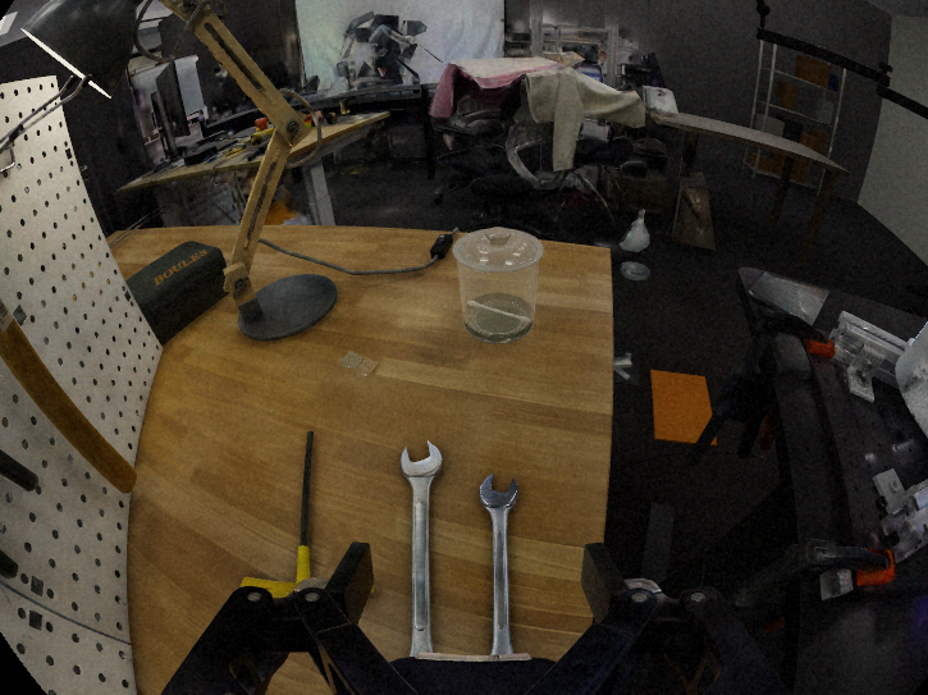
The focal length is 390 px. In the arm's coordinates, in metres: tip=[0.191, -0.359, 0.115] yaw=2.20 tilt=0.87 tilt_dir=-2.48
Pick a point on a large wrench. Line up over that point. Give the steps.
Large wrench: pixel (420, 563)
Spot straight below the gripper: (483, 600)
Gap right in the picture ≈ -0.045 m
Gap up in the picture ≈ 0.025 m
Picture right, in the arm's axes = (cos(yaw), sin(yaw)) = (cos(2.20), sin(2.20)) = (-0.589, 0.808)
Picture up, in the arm's axes = (-sin(yaw), cos(yaw)) = (-0.808, -0.589)
Move = gap right × picture right + gap up × picture up = -0.045 × (-0.589, 0.808) + 0.025 × (-0.808, -0.589) = (0.006, -0.051) m
Goal = tip + move = (0.191, -0.359) + (0.006, -0.051) = (0.197, -0.410) m
Distance to move = √(0.006² + (-0.051)²) = 0.051 m
Lined up to begin with (within 0.02 m)? 0.051 ≥ 0.02, so no
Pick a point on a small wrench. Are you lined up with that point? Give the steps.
Small wrench: pixel (493, 502)
Spot straight below the gripper: (483, 600)
Gap right in the picture ≈ 0.007 m
Gap up in the picture ≈ 0.076 m
Picture right, in the arm's axes = (cos(yaw), sin(yaw)) = (cos(2.20), sin(2.20)) = (-0.589, 0.808)
Picture up, in the arm's axes = (-sin(yaw), cos(yaw)) = (-0.808, -0.589)
Move = gap right × picture right + gap up × picture up = 0.007 × (-0.589, 0.808) + 0.076 × (-0.808, -0.589) = (-0.066, -0.039) m
Goal = tip + move = (0.191, -0.359) + (-0.066, -0.039) = (0.125, -0.398) m
Distance to move = √((-0.066)² + (-0.039)²) = 0.077 m
Lined up (within 0.02 m)? 0.077 ≥ 0.02, so no
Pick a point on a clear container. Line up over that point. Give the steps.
Clear container: pixel (488, 303)
Spot straight below the gripper: (483, 600)
Gap right in the picture ≈ 0.006 m
Gap up in the picture ≈ 0.264 m
Picture right, in the arm's axes = (cos(yaw), sin(yaw)) = (cos(2.20), sin(2.20)) = (-0.589, 0.808)
Picture up, in the arm's axes = (-sin(yaw), cos(yaw)) = (-0.808, -0.589)
Move = gap right × picture right + gap up × picture up = 0.006 × (-0.589, 0.808) + 0.264 × (-0.808, -0.589) = (-0.217, -0.151) m
Goal = tip + move = (0.191, -0.359) + (-0.217, -0.151) = (-0.026, -0.510) m
Distance to move = √((-0.217)² + (-0.151)²) = 0.264 m
Lined up to begin with (within 0.02 m)? 0.264 ≥ 0.02, so no
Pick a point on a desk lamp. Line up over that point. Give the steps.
Desk lamp: pixel (302, 301)
Spot straight below the gripper: (483, 600)
Gap right in the picture ≈ -0.245 m
Gap up in the picture ≈ 0.349 m
Picture right, in the arm's axes = (cos(yaw), sin(yaw)) = (cos(2.20), sin(2.20)) = (-0.589, 0.808)
Picture up, in the arm's axes = (-sin(yaw), cos(yaw)) = (-0.808, -0.589)
Move = gap right × picture right + gap up × picture up = -0.245 × (-0.589, 0.808) + 0.349 × (-0.808, -0.589) = (-0.138, -0.404) m
Goal = tip + move = (0.191, -0.359) + (-0.138, -0.404) = (0.053, -0.763) m
Distance to move = √((-0.138)² + (-0.404)²) = 0.427 m
Lined up to begin with (within 0.02 m)? 0.427 ≥ 0.02, so no
